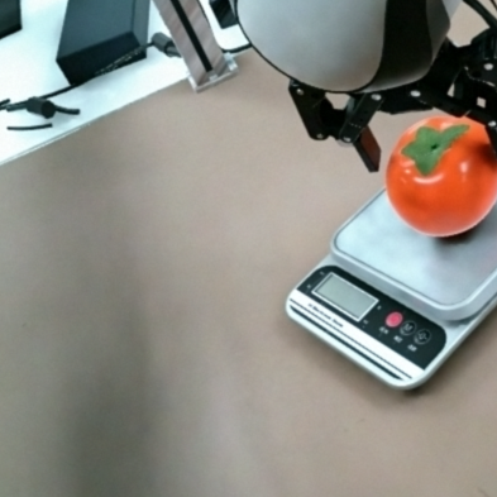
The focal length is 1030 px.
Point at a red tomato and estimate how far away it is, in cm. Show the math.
Pixel: (431, 159)
Edge pixels: (414, 124), (471, 227)
Apparent size = √((471 − 414)² + (227 − 124)²) = 118 px
True size ≈ 8.6 cm
Distance from the camera = focal length × true size / apparent size = 1030 × 8.6 / 118 = 75.1 cm
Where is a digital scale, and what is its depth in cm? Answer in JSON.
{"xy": [412, 291], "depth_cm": 70.4}
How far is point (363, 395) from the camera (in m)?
0.70
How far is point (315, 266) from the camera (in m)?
0.81
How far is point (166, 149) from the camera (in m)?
1.01
